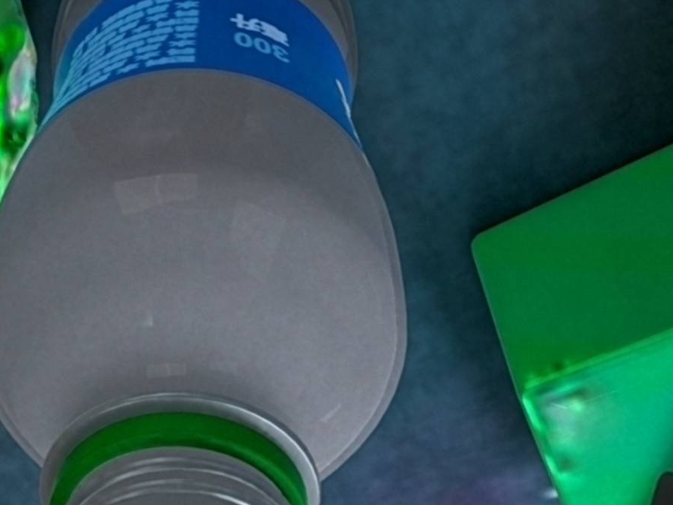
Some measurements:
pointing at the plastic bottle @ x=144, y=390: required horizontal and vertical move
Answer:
Left 1.1 cm and up 0.6 cm
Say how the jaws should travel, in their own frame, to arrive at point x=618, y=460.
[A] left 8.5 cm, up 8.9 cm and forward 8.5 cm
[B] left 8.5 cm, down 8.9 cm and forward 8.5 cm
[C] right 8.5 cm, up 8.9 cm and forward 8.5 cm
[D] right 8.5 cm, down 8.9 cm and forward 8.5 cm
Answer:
[D] right 8.5 cm, down 8.9 cm and forward 8.5 cm
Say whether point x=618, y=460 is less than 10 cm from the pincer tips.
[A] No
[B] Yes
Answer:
[A] No
